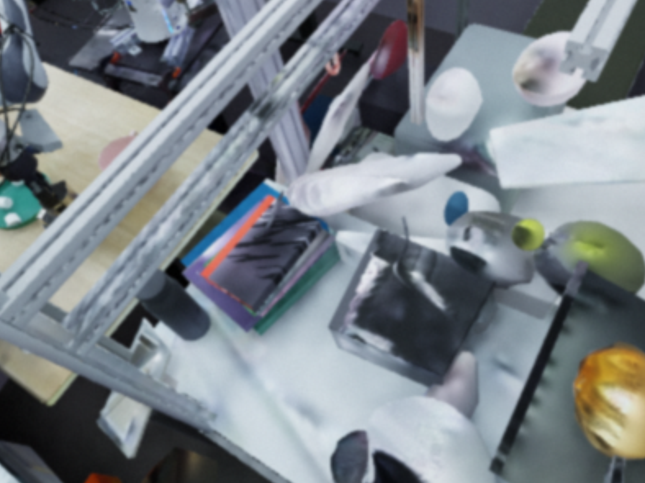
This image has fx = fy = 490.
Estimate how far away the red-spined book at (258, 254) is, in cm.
102.0
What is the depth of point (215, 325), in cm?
113.0
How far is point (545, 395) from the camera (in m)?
0.711
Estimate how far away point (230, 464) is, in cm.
164.5
